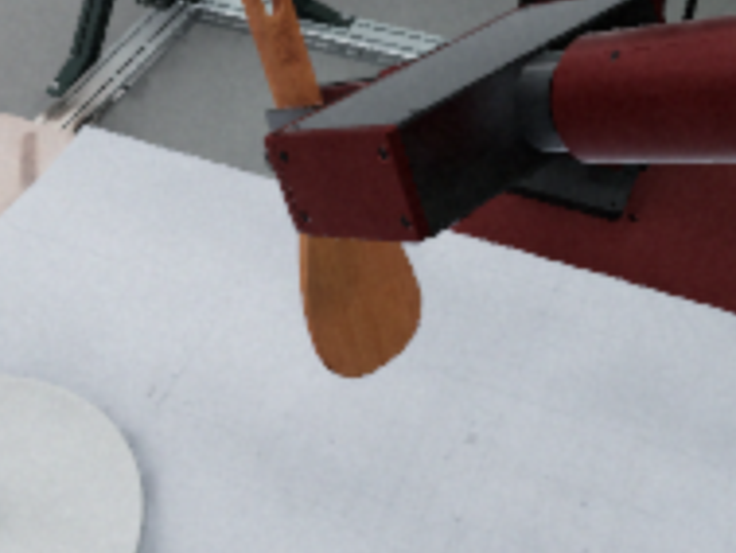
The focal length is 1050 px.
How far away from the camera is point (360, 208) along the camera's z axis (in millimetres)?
384

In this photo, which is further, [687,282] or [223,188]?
[687,282]

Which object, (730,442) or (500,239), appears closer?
(730,442)

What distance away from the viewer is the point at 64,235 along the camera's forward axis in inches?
29.39

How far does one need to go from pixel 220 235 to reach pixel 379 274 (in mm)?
217

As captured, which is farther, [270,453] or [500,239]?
[500,239]

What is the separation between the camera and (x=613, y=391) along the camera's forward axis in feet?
2.160

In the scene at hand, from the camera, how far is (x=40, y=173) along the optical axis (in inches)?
32.19

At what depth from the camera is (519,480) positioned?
24.18 inches

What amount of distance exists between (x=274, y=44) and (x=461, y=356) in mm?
258

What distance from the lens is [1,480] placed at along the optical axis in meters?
0.592

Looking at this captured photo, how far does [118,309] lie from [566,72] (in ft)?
1.360

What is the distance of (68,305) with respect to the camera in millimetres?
700

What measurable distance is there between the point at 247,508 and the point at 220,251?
207 mm

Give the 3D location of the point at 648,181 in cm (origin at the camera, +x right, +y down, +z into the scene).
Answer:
(31.9, -11.0, 124.1)

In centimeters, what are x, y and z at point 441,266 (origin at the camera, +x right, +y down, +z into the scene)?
(4.9, -0.7, 72.7)

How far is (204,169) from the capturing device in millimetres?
793
